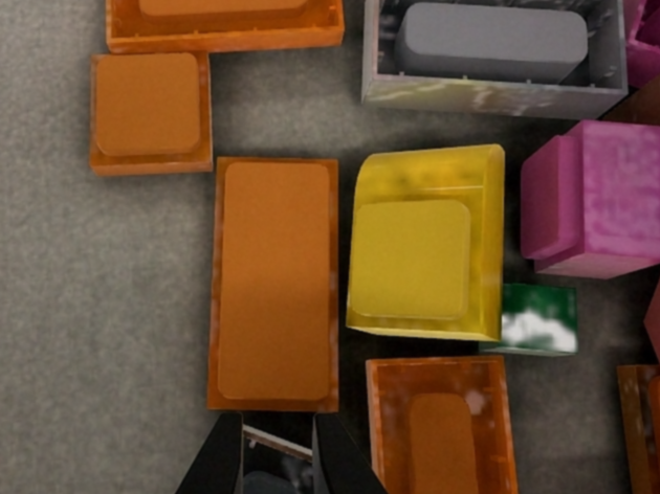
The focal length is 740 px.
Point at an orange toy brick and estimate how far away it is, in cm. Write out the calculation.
Position in the image: (285, 335)
Edge pixels: (272, 410), (278, 158)
Size in the image = √((278 - 272)² + (410 - 158)²) = 252 px
Physical size ≈ 6.2 cm
Distance = focal length × physical size / size in the image = 740 × 6.2 / 252 = 18.2 cm
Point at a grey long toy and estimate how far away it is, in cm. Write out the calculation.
Position in the image: (489, 38)
Edge pixels: (363, 35), (625, 51)
Size in the image = √((625 - 363)² + (51 - 35)²) = 262 px
Physical size ≈ 6.6 cm
Distance = focal length × physical size / size in the image = 740 × 6.6 / 262 = 18.6 cm
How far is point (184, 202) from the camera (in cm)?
20.3
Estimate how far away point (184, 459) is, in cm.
18.6
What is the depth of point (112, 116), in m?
0.193
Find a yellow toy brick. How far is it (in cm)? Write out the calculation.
Position in the image: (449, 205)
Edge pixels: (423, 336), (427, 149)
Size in the image = √((427 - 423)² + (336 - 149)²) = 187 px
Physical size ≈ 4.6 cm
Distance = focal length × physical size / size in the image = 740 × 4.6 / 187 = 18.2 cm
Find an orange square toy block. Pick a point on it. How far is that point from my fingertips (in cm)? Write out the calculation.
Where the fingertips would meet: at (277, 432), depth ≈ 14.3 cm
Orange square toy block: at (148, 135), depth ≈ 19.2 cm
Forward = object depth - fingertip depth = 19.2 - 14.3 = 4.9 cm
Right of the fingertips ≈ -3.2 cm
Down from the fingertips ≈ -6.1 cm
Total distance = √(forward² + right² + down²) = √(4.9² + (-3.2)² + (-6.1)²) = 8.5 cm
